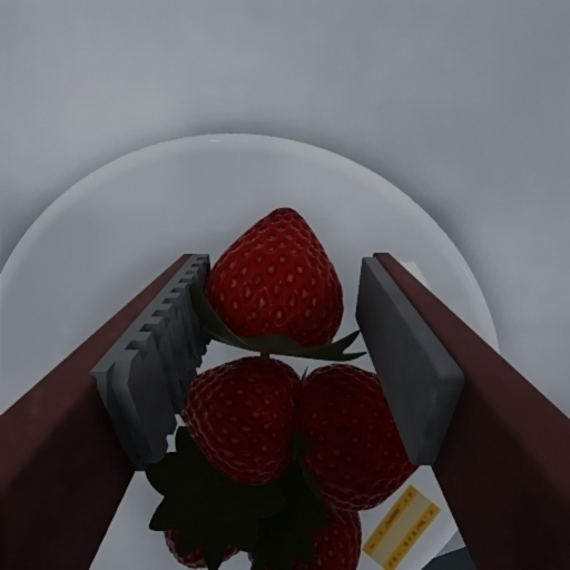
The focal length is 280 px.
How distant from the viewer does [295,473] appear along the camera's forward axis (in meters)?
0.083

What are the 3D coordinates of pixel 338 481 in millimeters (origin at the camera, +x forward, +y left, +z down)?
(61, -12, 43)

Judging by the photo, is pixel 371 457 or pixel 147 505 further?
pixel 147 505

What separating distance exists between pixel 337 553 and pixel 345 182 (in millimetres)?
94

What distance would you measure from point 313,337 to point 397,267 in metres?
0.024

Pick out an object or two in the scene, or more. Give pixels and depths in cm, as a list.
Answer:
- red strawberry [249,292]: 5.7 cm

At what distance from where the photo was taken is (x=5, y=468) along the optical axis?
0.024 m

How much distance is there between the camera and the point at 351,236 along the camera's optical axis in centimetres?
7.9

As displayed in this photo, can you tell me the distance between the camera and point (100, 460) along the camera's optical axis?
0.034 meters

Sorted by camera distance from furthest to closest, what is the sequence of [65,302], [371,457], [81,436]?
[65,302] → [371,457] → [81,436]

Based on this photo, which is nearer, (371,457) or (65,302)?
(371,457)

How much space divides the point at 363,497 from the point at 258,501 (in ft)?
0.092

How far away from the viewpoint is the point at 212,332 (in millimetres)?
63

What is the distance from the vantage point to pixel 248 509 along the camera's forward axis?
0.071m

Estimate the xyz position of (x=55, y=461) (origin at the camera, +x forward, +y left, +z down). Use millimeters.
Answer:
(28, 23, 17)

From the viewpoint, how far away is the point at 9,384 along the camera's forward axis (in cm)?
8.5

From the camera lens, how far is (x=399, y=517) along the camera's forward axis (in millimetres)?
88

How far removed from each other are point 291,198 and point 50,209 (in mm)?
66
